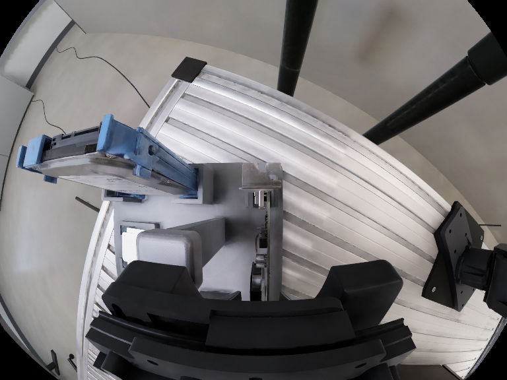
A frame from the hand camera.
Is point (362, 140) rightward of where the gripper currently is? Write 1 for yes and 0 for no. 1
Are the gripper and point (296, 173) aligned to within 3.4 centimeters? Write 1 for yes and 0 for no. 0
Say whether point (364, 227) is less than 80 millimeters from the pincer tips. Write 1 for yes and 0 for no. 0
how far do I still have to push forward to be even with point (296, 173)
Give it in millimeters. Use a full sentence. To be level with point (296, 173), the gripper must still advance 111 millimeters.
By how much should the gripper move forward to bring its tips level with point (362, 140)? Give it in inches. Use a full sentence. Along the tool axis, point (362, 140) sits beyond the tool tip by 5.1 inches.
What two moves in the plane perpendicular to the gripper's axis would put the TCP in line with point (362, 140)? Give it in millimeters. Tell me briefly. Go 132 millimeters to the right and 114 millimeters up.
